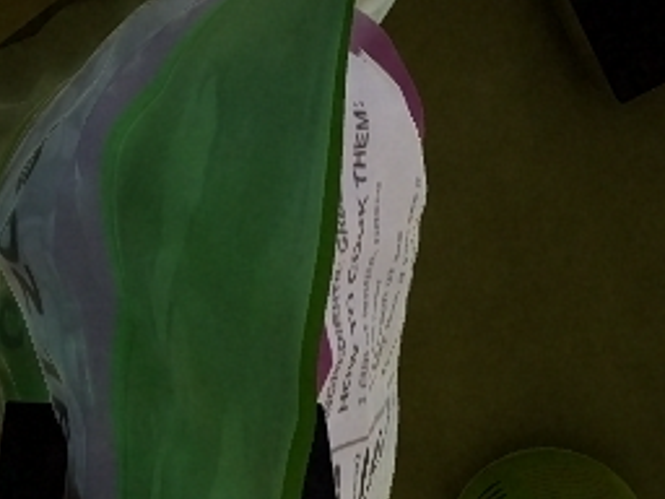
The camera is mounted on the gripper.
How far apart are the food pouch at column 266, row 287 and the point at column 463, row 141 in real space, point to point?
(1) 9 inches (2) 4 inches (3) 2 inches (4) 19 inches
(4)

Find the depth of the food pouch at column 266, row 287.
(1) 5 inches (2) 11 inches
(1)

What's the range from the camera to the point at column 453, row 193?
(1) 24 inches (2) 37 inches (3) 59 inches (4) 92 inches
(1)

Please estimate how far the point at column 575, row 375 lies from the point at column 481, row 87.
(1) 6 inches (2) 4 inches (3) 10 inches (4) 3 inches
(2)

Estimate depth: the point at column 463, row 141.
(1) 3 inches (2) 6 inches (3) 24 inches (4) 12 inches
(3)

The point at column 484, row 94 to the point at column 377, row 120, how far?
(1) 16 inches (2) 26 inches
(1)

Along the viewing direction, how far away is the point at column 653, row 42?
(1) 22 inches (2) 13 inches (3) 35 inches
(1)

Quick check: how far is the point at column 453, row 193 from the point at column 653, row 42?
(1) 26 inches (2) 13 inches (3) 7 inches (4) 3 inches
(4)

